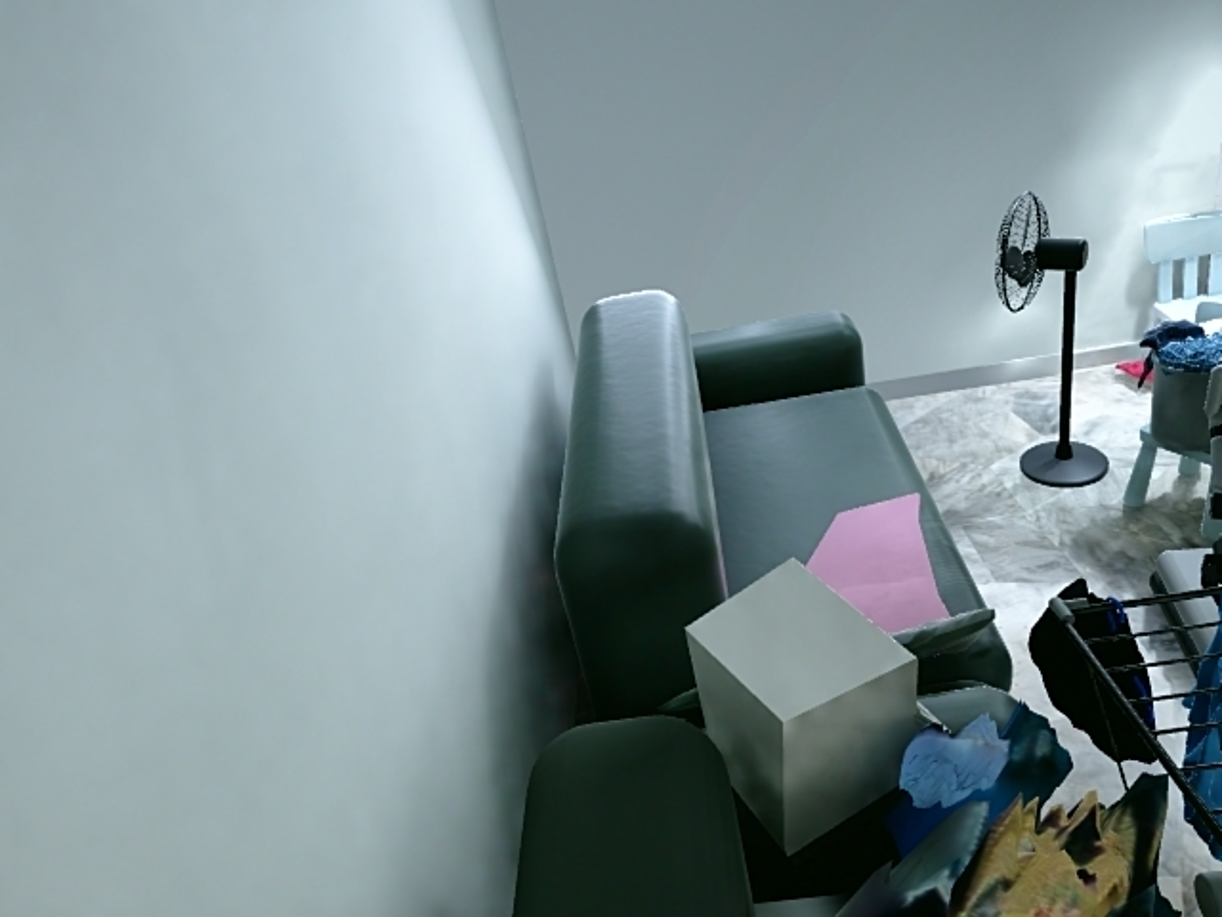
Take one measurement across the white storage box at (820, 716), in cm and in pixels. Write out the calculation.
Actual size ≈ 45.2 cm
Endpoints: (739, 592), (875, 800)
Apparent size = √((875 - 739)² + (800 - 592)²) = 249 px
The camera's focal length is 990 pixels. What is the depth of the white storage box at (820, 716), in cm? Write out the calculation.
Depth = focal length · actual size / apparent size = 990 · 45.2 / 249 = 179.7 cm
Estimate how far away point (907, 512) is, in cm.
284.5
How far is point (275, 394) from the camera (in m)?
1.337
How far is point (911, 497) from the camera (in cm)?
290.6
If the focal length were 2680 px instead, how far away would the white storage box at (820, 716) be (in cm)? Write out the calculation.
Depth = focal length · actual size / apparent size = 2680 · 45.2 / 249 = 486.5 cm
